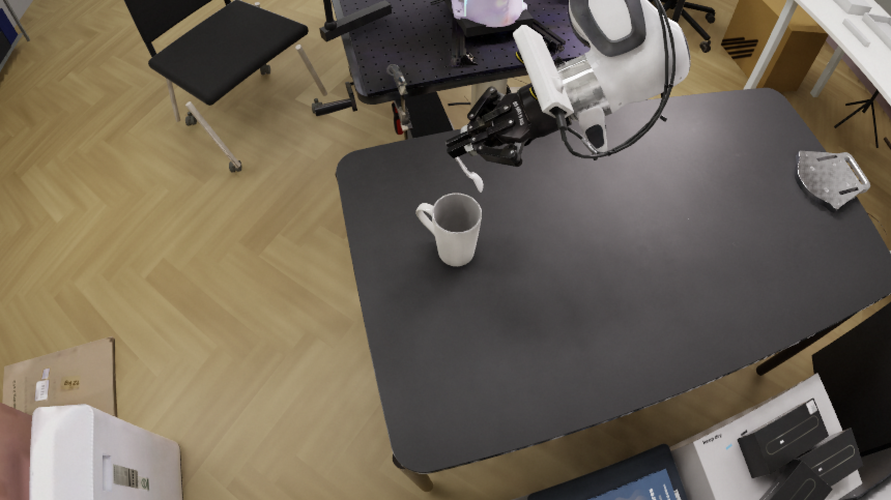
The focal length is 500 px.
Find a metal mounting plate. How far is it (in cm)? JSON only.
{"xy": [813, 175], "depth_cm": 101.7}
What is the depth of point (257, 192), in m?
1.992
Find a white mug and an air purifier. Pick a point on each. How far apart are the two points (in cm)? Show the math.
White mug: at (457, 209), depth ≈ 90.1 cm
Air purifier: at (143, 488), depth ≈ 117.4 cm
Offset in the image plane ≈ 115.2 cm
Depth offset = 117.4 - 90.1 = 27.3 cm
Straight-line distance = √(offset in the image plane² + depth offset²) = √(115.2² + 27.3²) = 118.4 cm
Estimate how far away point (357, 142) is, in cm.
210.6
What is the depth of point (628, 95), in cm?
58.0
